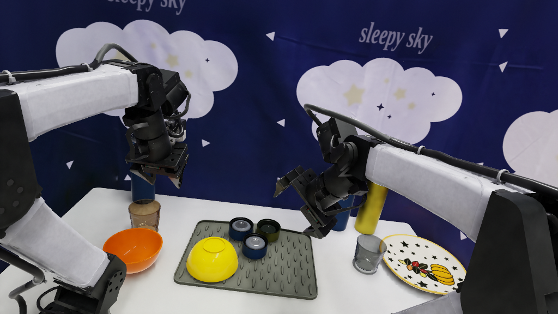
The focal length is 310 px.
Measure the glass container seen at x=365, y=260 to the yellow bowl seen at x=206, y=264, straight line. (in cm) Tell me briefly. ~37.8 centimetres
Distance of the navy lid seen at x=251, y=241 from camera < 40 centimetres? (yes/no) No.
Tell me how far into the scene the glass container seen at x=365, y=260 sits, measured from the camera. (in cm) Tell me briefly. Roughly 75.6 centimetres from the viewpoint.
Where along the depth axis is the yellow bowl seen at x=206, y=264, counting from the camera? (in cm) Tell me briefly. Close to 66.8 centimetres.
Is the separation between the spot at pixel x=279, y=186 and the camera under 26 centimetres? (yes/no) No.
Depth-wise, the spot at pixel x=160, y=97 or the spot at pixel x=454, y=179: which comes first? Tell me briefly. The closer one is the spot at pixel x=454, y=179.
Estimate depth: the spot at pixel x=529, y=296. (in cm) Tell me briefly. Approximately 22.4 centimetres.
